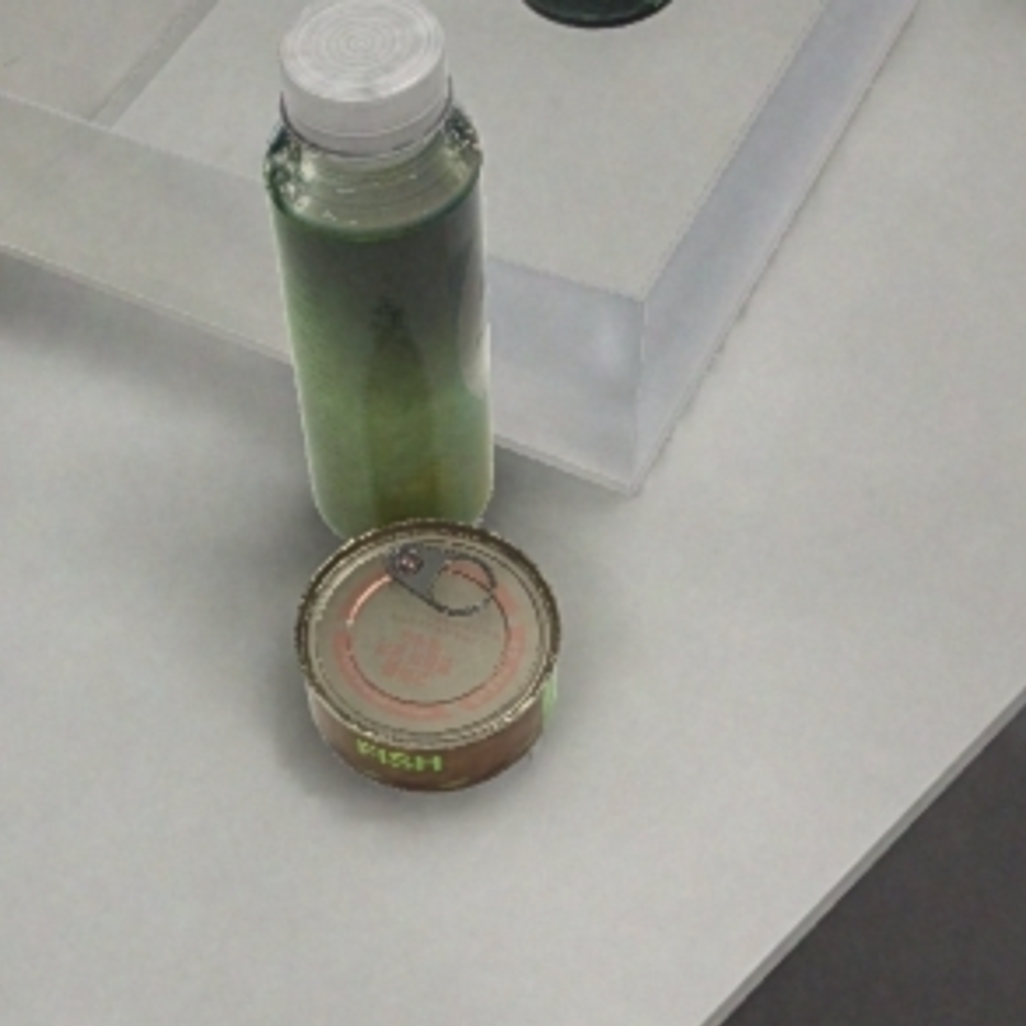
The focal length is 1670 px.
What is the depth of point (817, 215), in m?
0.590
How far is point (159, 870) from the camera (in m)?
0.479
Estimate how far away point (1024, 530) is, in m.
0.508
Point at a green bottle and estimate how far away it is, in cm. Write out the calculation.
Position in the image: (358, 257)
Edges: (287, 319), (486, 302)
Apparent span = √((486 − 287)² + (319 − 302)²) = 200 px
Actual span ≈ 5.4 cm
Depth = focal length × actual span / apparent span = 1670 × 5.4 / 200 = 45.1 cm
